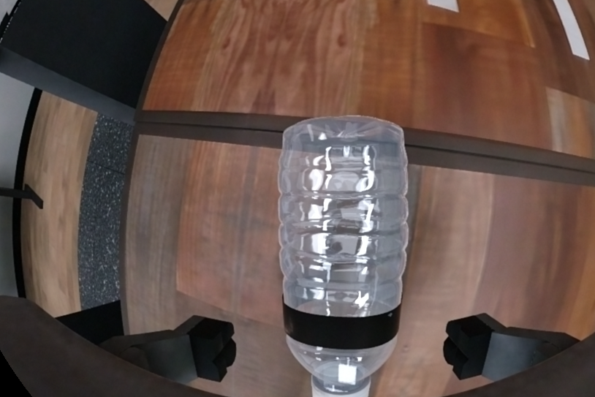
- Sideways adjustment for the point at <369, 50>, in cm? Round it.
- That's 2 cm right.
- How do I reposition the tool tip sideways and up or down so it's aimed at the point at <325, 89>, in cm? Round it.
- 1 cm left and 12 cm up should do it.
- Is the point at <402, 11> left or right of the gripper, and by how much, in cm? Round it.
- It's 5 cm right.
- Am I, at my fingertips, closer than 9 cm to the water bottle at <337, 172>?
- Yep.
- up or down in the cam view to aim at the point at <369, 50>
- The gripper should go up.
